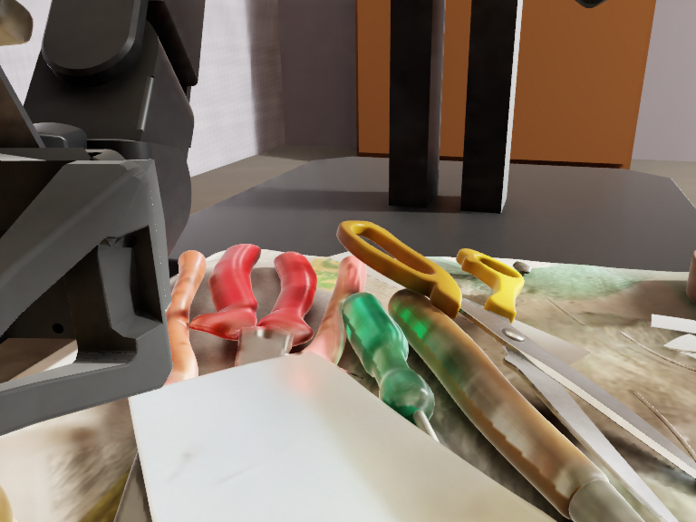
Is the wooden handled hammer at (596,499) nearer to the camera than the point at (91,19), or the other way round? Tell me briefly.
The wooden handled hammer at (596,499) sits closer.
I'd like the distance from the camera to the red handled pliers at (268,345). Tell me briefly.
257 mm, roughly.
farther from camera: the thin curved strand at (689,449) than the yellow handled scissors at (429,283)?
nope
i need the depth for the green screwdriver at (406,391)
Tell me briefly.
Its depth is about 211 mm.
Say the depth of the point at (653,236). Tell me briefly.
It's 610 mm away.
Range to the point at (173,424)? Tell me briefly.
About 203 mm.
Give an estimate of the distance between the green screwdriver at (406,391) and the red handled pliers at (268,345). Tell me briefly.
Looks like 74 mm.
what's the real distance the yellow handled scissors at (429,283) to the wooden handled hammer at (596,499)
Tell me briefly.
My estimate is 137 mm.
